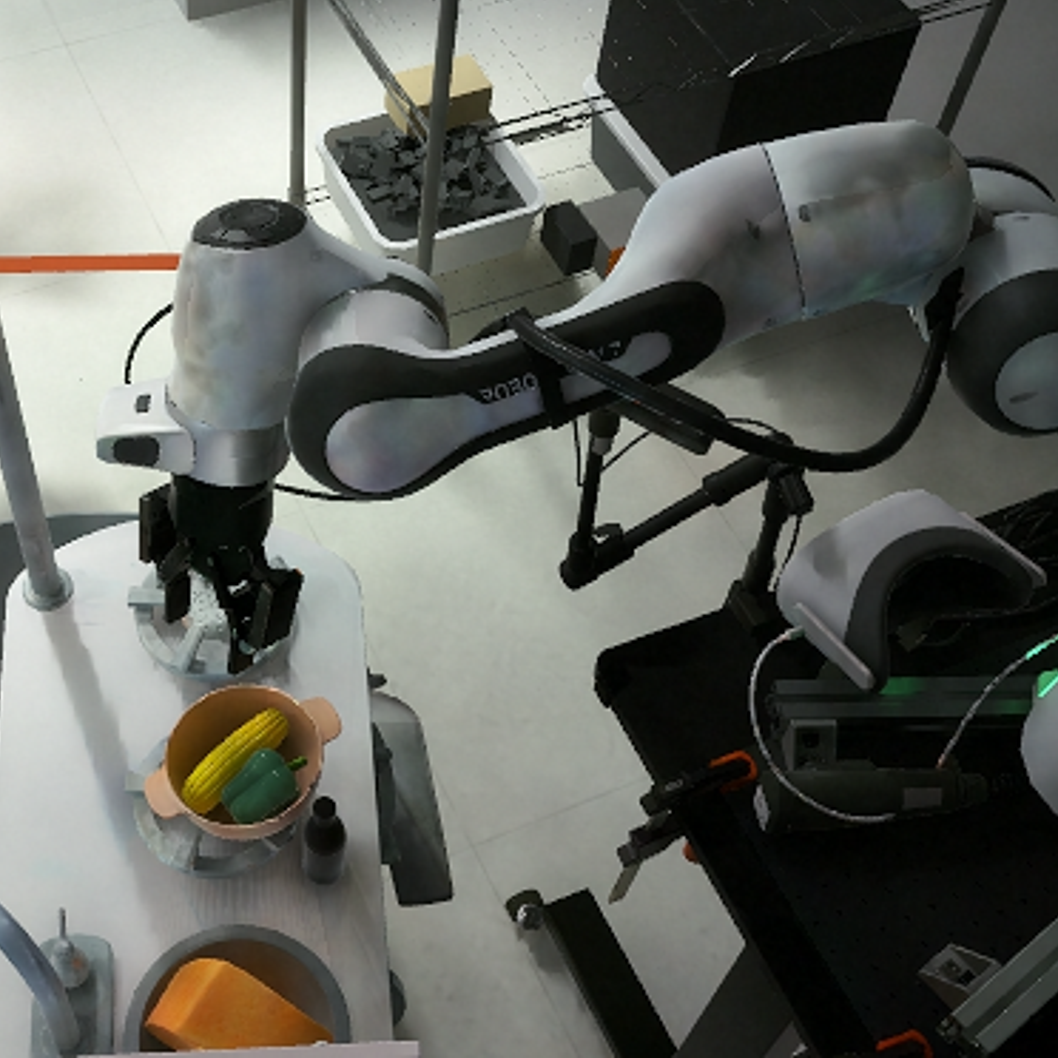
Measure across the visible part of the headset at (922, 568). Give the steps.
Physical span ≈ 19.2 cm
Edge pixels: (807, 636), (989, 530)
Apparent span = sqrt((989 - 807)^2 + (636 - 530)^2) = 211 px
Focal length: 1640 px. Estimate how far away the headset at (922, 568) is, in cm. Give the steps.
Distance = focal length * physical span / apparent span = 1640 * 19.2 / 211 = 149.2 cm
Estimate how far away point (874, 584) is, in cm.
138.0
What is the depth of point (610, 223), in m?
2.659
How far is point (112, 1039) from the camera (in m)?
1.173
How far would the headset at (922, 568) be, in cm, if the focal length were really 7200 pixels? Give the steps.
Distance = focal length * physical span / apparent span = 7200 * 19.2 / 211 = 655.2 cm
